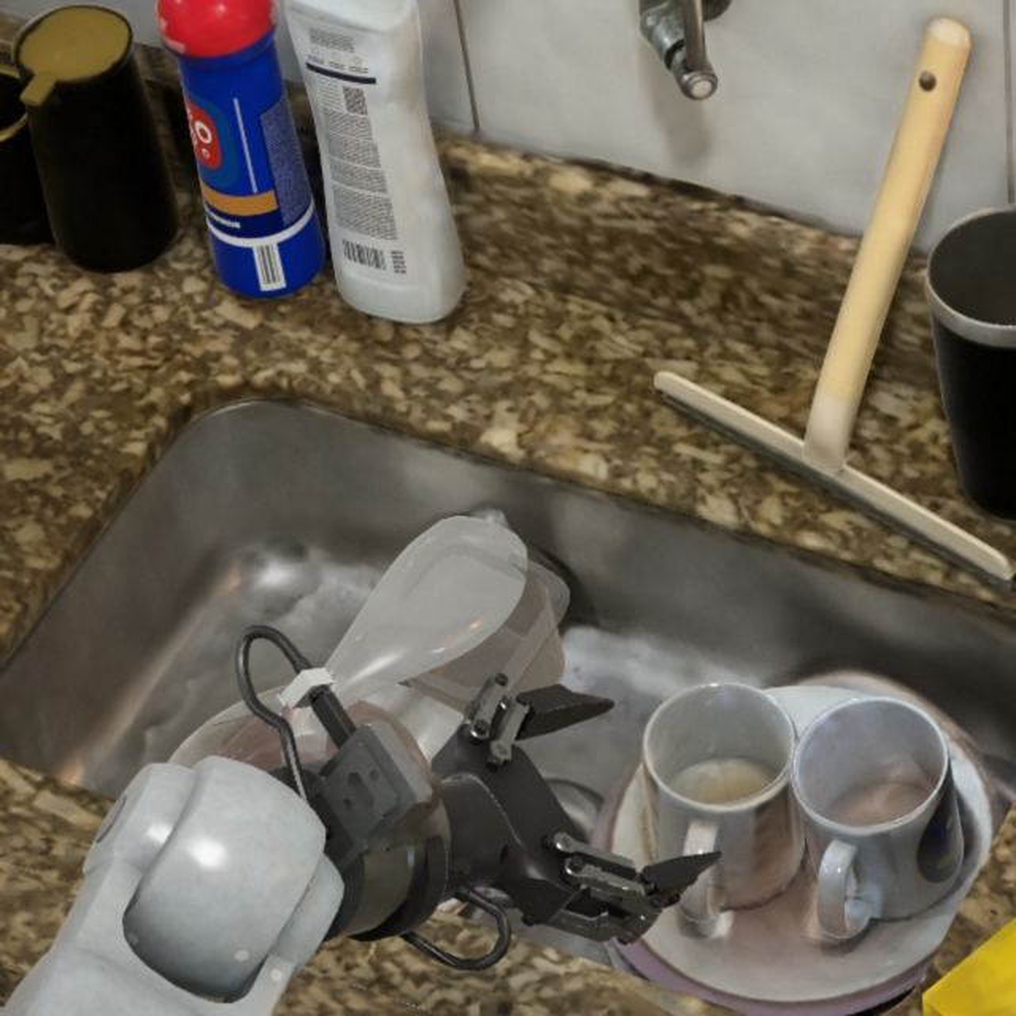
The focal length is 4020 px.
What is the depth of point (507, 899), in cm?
224.5
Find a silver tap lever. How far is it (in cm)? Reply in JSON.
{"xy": [692, 62], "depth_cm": 207.9}
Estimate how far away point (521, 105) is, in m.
2.283
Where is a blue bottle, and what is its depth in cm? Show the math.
Position in the image: (267, 227)
Endpoints: (195, 153), (296, 133)
Apparent size = sqrt((296 - 195)**2 + (153 - 133)**2) = 103 px
Real size ~ 5.9 cm
Depth = focal length * real size / apparent size = 4020 * 5.9 / 103 = 230.3 cm
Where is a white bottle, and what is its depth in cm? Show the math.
Position in the image: (380, 107)
Endpoints: (322, 168), (434, 147)
Apparent size = sqrt((434 - 322)**2 + (168 - 147)**2) = 114 px
Real size ~ 6.5 cm
Depth = focal length * real size / apparent size = 4020 * 6.5 / 114 = 229.2 cm
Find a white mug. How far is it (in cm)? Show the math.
Position in the image: (883, 773)
Endpoints: (857, 697), (898, 917)
Apparent size = sqrt((898 - 857)**2 + (917 - 697)**2) = 224 px
Real size ~ 12.2 cm
Depth = focal length * real size / apparent size = 4020 * 12.2 / 224 = 218.9 cm
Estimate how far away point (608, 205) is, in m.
2.268
